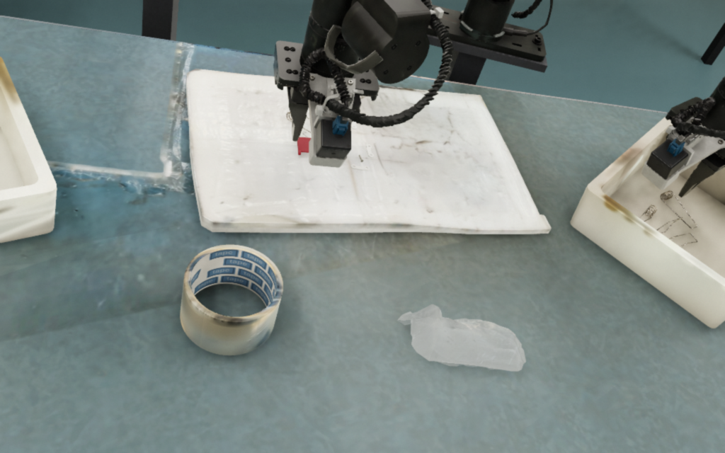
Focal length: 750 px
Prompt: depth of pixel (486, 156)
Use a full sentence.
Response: The z-distance from the camera to pixel (486, 156) is 0.924 m.

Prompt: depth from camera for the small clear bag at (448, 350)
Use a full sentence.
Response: The camera sees the small clear bag at (448, 350) at a depth of 0.697 m.

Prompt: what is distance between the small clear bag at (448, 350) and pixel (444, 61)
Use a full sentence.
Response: The small clear bag at (448, 350) and pixel (444, 61) are 0.262 m apart.

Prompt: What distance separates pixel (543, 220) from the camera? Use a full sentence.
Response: The distance from the camera to pixel (543, 220) is 0.867 m.

